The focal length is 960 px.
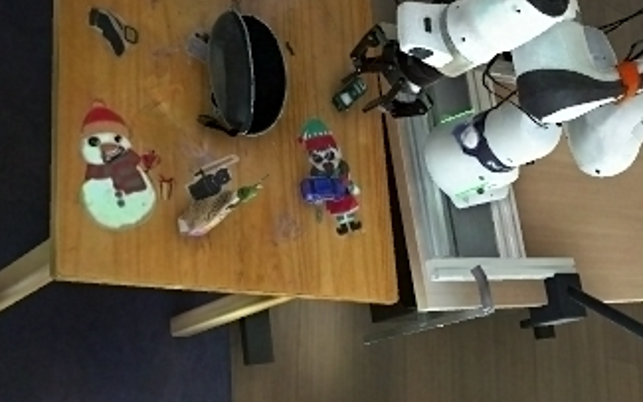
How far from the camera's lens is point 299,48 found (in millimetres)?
1363

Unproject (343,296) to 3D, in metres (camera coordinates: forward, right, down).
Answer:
(1.291, 0.029, 0.127)

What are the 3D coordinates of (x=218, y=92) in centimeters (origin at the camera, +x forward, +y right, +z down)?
(120.9, -12.9, -13.7)

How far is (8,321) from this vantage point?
1.551 meters

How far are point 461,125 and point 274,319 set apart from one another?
832mm

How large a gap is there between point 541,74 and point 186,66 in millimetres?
447

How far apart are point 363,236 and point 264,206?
16.8cm

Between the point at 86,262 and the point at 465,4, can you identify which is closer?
the point at 86,262

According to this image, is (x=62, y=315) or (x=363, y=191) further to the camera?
(x=62, y=315)

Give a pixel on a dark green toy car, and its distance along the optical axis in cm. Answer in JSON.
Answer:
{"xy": [343, 103], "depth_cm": 137.0}

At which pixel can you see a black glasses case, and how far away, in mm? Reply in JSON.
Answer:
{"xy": [248, 96], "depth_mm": 1191}

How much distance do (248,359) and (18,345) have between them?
72.1 centimetres

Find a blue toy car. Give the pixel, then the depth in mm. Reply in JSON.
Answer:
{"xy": [319, 189], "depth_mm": 1284}

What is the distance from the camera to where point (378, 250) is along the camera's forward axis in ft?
4.442

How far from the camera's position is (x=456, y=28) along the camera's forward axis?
118.6 cm

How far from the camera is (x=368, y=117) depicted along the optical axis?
1.413 metres

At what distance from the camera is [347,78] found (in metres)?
1.366

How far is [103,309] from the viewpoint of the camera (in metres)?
1.658

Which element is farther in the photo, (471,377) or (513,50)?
(471,377)

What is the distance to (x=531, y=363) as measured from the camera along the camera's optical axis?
292.2 centimetres
